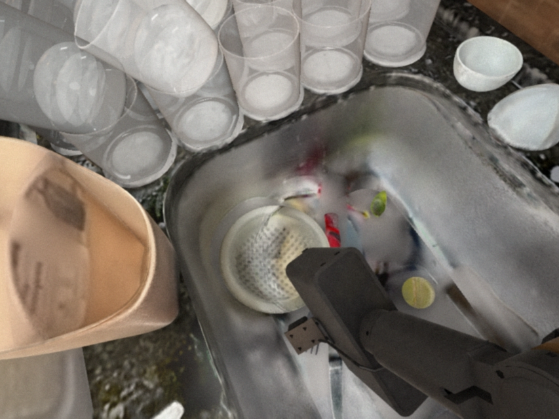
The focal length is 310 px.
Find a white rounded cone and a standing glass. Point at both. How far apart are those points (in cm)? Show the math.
White rounded cone: pixel (539, 126), depth ≈ 29.0 cm
Standing glass: pixel (148, 141), depth ≈ 30.0 cm
Gap across the image ≈ 36.9 cm
Depth gap = 30.0 - 29.0 = 1.0 cm
Total distance = √(gap across the image² + depth gap²) = √(36.9² + 1.0²) = 36.9 cm
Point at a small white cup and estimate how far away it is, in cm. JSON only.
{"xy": [477, 54], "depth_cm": 35.5}
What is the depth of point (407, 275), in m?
0.446
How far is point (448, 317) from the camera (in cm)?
41.6
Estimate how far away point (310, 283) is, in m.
0.249
